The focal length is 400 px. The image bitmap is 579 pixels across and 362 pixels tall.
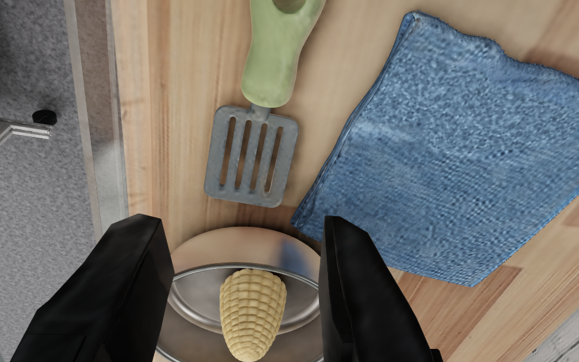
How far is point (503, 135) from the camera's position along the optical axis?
153mm

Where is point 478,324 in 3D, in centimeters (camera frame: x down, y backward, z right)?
(8.6, -24.2, 11.4)

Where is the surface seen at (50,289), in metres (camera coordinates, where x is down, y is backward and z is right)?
(0.314, -1.168, -0.691)

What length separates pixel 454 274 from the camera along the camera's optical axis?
19.9 centimetres

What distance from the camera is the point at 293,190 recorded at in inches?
7.02

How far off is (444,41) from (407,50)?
0.039 ft

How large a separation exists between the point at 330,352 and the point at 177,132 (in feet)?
0.35

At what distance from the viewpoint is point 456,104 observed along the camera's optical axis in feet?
0.48

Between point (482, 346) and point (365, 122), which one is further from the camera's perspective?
point (482, 346)

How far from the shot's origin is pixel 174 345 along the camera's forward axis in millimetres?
212

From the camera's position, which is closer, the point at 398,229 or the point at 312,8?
the point at 312,8

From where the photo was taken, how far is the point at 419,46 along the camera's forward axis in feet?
0.43

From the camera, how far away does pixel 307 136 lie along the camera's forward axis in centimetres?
16.1

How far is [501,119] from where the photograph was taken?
5.86 inches

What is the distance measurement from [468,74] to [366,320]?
10.0cm

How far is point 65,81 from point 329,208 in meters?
0.78

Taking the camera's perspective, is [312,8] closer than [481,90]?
Yes
